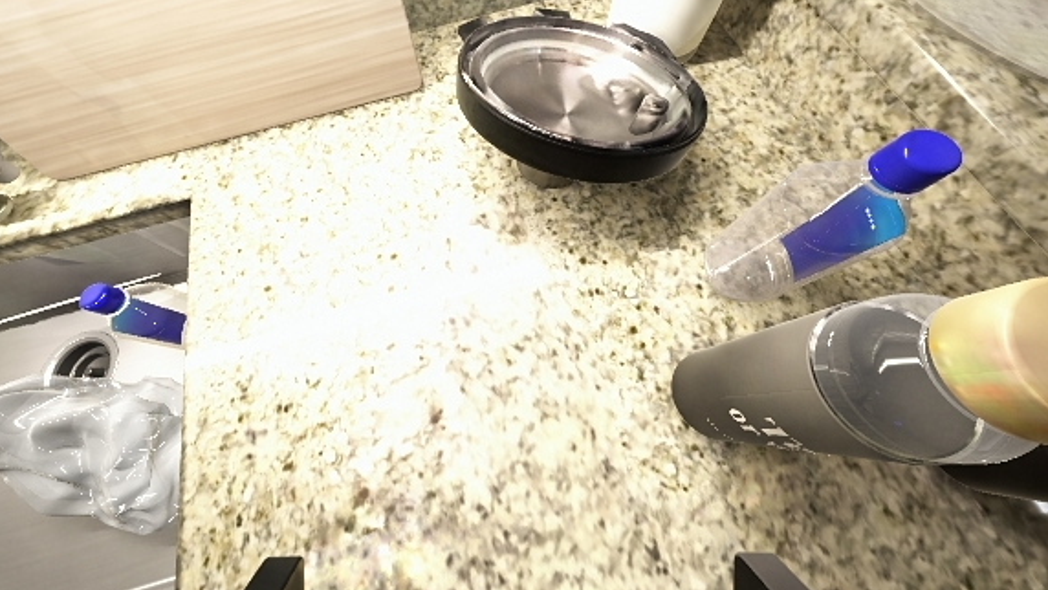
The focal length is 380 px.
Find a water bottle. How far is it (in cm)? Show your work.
Pixel: (143, 321)
Endpoints: (141, 342), (153, 284)
Apparent span = sqrt((153 - 141)^2 + (342 - 284)^2) = 59 px
Real span: about 6.5 cm
Depth = focal length * real span / apparent span = 380 * 6.5 / 59 = 41.9 cm
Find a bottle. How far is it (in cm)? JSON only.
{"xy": [878, 350], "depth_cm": 14.9}
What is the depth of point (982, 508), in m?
0.280
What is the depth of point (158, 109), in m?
0.422
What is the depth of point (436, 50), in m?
0.500
